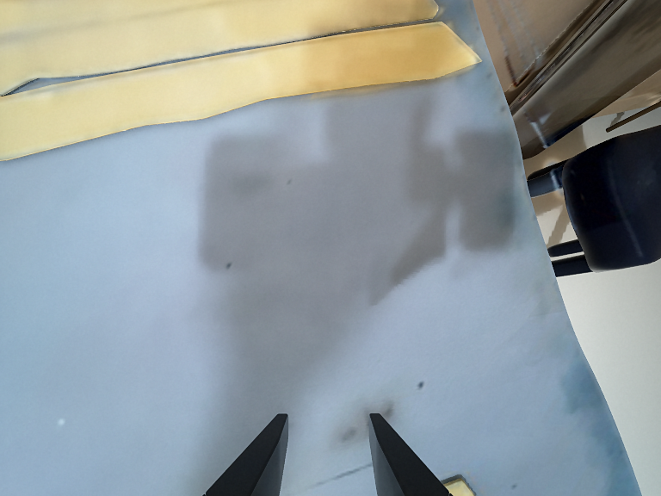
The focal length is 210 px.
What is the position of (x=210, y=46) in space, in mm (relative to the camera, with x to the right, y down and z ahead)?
(-77, -129, 136)

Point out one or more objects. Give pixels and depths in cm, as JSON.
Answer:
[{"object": "yellow dough strip", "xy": [269, 67], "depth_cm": 13.8}]

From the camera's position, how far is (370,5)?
0.486 ft

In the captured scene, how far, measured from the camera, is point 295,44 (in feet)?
0.464

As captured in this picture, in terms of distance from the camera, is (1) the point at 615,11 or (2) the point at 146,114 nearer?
(2) the point at 146,114

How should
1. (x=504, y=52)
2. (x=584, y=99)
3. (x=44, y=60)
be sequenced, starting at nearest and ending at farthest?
(x=44, y=60) < (x=504, y=52) < (x=584, y=99)

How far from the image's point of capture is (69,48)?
128 mm

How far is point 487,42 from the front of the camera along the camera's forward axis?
1.463ft

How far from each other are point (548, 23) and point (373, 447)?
78.2 cm

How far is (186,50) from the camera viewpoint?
0.441 feet

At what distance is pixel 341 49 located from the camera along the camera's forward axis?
144mm

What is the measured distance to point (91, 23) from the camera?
13.1 cm

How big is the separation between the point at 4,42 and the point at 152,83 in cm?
8.5

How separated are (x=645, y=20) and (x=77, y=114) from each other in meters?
0.945

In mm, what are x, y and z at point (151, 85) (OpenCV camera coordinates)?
(-110, -100, 131)

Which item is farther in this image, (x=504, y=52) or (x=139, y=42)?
(x=504, y=52)

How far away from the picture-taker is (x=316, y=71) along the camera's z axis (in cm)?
14.1

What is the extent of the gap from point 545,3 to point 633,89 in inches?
40.30
